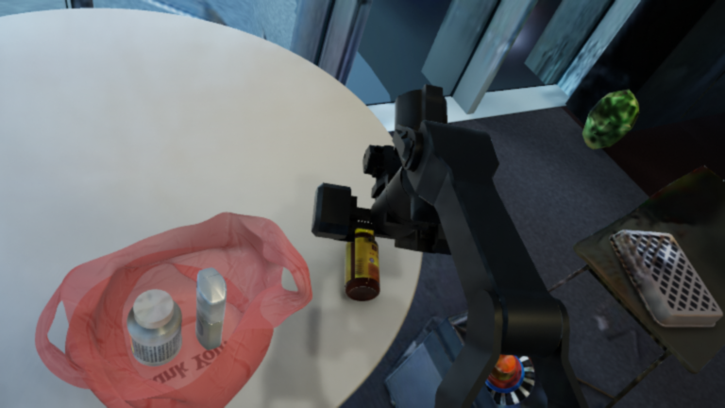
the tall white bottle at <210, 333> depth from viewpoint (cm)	56.9
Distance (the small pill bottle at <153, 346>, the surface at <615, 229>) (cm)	138.4
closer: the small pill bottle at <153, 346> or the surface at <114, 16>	small pill bottle at <153, 346>
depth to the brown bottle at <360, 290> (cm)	68.4
